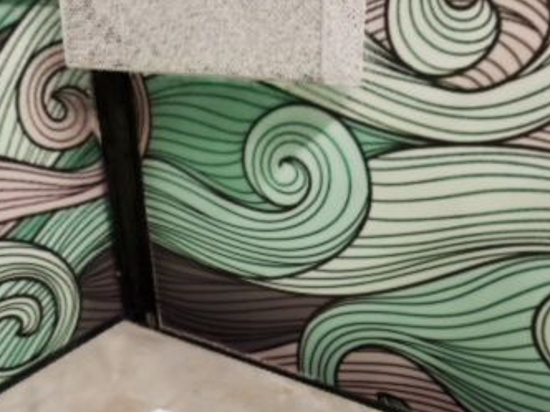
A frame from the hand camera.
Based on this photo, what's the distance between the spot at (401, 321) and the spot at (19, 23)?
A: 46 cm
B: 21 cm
A
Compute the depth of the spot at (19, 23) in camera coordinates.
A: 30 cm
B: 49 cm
B
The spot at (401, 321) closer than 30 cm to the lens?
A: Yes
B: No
B
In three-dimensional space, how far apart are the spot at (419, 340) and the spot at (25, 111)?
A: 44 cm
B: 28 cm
A
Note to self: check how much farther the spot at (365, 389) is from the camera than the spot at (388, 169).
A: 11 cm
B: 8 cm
B
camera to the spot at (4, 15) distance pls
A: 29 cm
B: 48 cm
B
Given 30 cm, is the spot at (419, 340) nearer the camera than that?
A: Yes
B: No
B
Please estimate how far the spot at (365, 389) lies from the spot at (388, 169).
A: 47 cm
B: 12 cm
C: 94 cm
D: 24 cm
D
